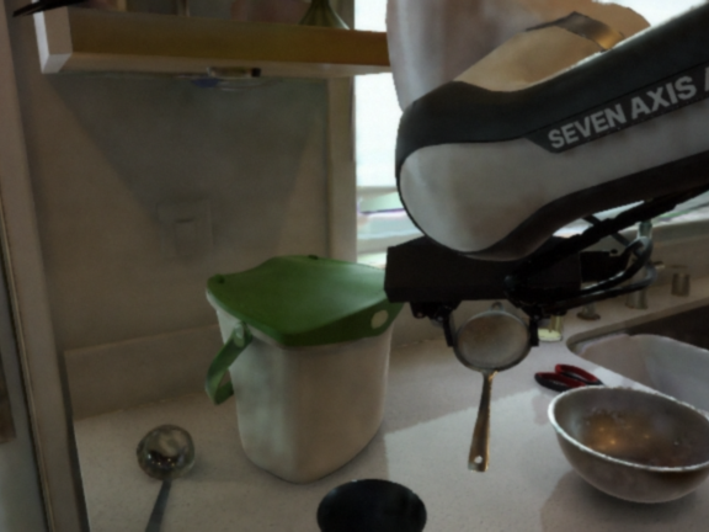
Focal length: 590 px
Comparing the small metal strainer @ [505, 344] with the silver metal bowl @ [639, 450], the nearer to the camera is the small metal strainer.
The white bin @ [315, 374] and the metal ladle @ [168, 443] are 24.0 centimeters apart.
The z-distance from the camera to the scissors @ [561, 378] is 97.3 centimeters.
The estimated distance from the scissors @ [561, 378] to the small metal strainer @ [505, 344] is 48.5 centimeters.
